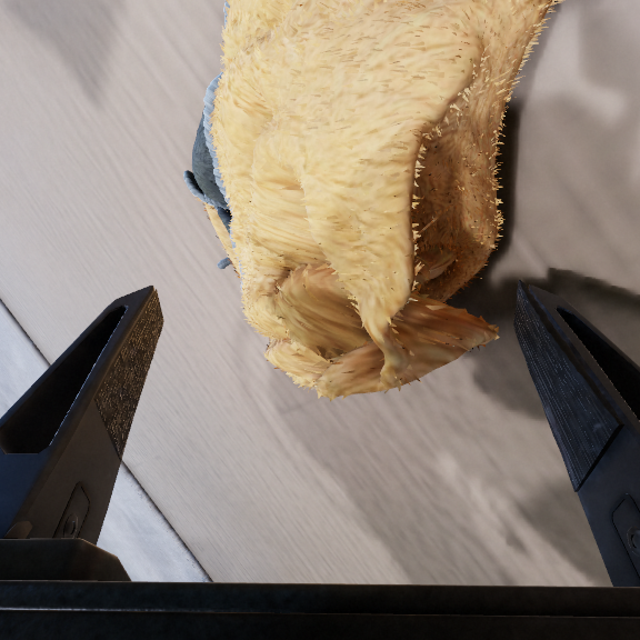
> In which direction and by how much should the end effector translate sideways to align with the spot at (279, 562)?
3.4 centimetres to the left.
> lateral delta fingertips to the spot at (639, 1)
5.9 centimetres to the right.
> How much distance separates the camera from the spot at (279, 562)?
41.2 centimetres.
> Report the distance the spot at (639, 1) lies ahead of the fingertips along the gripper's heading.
2.5 centimetres.
